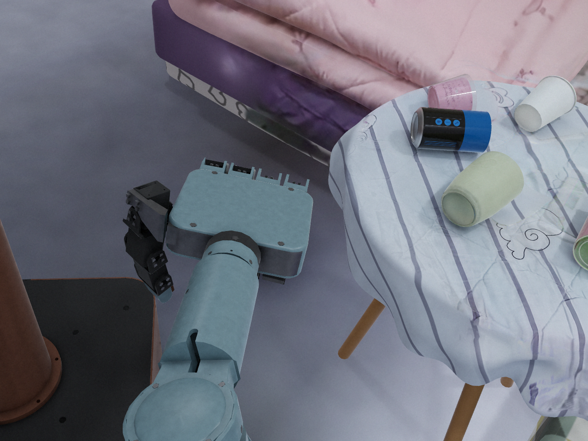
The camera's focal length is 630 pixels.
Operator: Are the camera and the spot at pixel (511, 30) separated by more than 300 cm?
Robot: no
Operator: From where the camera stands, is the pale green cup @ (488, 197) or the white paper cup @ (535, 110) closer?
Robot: pale green cup
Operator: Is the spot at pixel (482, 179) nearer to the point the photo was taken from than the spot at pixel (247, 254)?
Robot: no
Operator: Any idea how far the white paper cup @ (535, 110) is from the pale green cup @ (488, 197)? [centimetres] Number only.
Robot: 28.5
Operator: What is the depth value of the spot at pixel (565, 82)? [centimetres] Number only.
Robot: 108.5
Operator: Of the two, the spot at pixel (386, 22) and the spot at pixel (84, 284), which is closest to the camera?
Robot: spot at pixel (84, 284)
